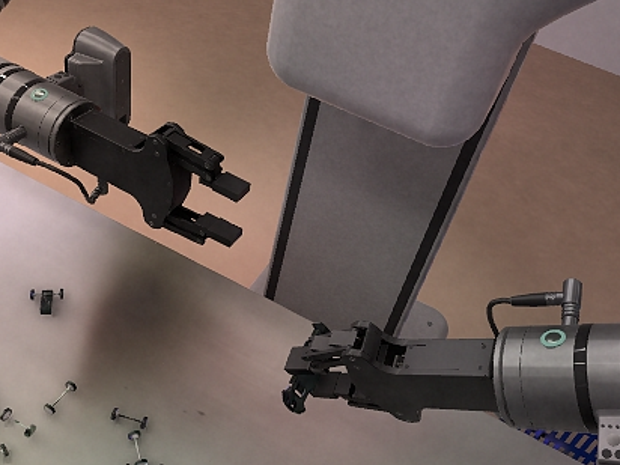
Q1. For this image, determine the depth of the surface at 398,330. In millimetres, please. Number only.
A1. 935

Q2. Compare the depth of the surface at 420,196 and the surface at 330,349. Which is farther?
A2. surface at 420,196

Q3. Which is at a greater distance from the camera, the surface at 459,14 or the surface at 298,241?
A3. surface at 298,241

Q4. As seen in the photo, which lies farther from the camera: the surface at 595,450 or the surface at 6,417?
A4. surface at 595,450

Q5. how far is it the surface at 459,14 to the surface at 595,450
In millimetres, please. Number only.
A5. 896

